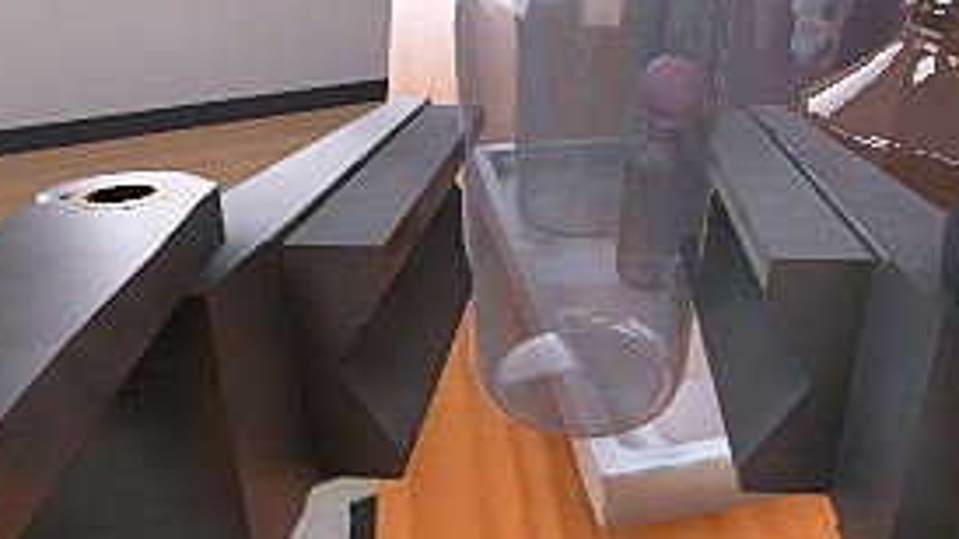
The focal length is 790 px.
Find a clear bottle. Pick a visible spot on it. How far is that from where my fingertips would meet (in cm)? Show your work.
Where the fingertips would meet: pixel (586, 183), depth ≈ 11.1 cm
Clear bottle: pixel (607, 8), depth ≈ 7.6 cm
Forward = object depth - fingertip depth = 7.6 - 11.1 = -3.5 cm
Right of the fingertips ≈ 0.1 cm
Down from the fingertips ≈ -1.2 cm
Total distance = √(forward² + right² + down²) = √((-3.5)² + 0.1² + (-1.2)²) = 3.7 cm
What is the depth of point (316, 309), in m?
0.061
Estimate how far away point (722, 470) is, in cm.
24.0
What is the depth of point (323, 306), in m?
0.060
